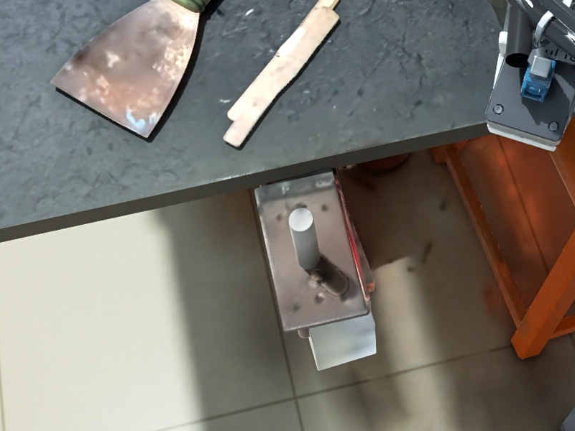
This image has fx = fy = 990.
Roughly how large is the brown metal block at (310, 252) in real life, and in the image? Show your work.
Actual size ≈ 12.7 cm
Edges: (290, 177), (340, 364)
Size in pixels = √((340 - 290)² + (364 - 177)²) = 194 px
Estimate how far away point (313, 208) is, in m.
0.607
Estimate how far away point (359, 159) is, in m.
0.622
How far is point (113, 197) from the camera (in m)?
0.598
